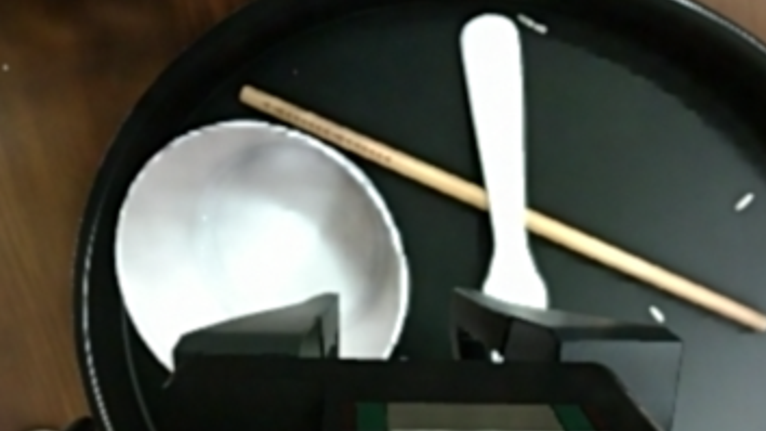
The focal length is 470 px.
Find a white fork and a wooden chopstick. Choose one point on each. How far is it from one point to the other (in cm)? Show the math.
White fork: at (487, 100), depth ~ 18.9 cm
Wooden chopstick: at (405, 165), depth ~ 20.0 cm
Difference across the image ~ 4.1 cm
Depth difference = 20.0 - 18.9 = 1.1 cm
Total distance = sqrt(difference across the image**2 + depth difference**2) = sqrt(4.1**2 + 1.1**2) = 4.2 cm
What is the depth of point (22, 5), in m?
0.236
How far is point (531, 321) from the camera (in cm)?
8.6
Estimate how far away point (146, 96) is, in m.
0.203
